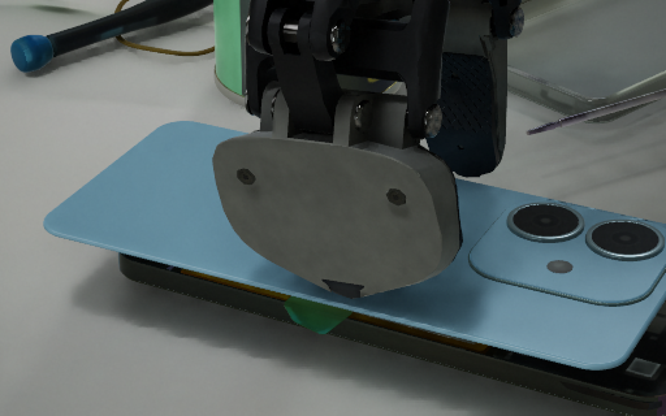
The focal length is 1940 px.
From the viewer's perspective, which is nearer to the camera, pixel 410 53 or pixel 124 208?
pixel 410 53

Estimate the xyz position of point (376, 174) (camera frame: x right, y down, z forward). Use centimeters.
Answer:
(1.0, -0.8, 44.9)

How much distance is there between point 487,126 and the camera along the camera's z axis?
524mm

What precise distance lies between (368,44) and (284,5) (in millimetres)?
22

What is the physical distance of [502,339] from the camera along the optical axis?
46.8 centimetres

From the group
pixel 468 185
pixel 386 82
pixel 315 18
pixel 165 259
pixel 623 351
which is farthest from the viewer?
pixel 386 82

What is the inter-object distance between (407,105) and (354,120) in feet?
0.042

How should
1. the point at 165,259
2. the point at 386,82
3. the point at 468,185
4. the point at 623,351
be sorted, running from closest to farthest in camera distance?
the point at 623,351
the point at 165,259
the point at 468,185
the point at 386,82

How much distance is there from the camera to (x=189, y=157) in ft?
1.815

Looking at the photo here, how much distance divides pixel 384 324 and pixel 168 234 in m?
0.062

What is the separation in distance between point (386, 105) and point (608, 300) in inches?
3.06

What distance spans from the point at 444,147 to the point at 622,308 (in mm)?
81

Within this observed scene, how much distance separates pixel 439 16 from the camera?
44.6 cm

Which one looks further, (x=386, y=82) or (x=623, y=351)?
(x=386, y=82)

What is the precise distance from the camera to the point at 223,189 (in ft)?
1.556

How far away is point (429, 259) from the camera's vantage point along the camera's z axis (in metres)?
0.459

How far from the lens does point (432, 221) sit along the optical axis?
451mm

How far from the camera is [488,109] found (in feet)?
1.714

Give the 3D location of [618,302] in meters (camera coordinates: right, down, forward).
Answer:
(0.071, 0.023, 0.481)

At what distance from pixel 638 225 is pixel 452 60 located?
0.066 m

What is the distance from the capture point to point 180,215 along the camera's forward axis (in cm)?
52.4

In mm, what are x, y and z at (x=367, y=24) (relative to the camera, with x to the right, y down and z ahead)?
(8, -43, 452)

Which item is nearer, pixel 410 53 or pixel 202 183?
pixel 410 53
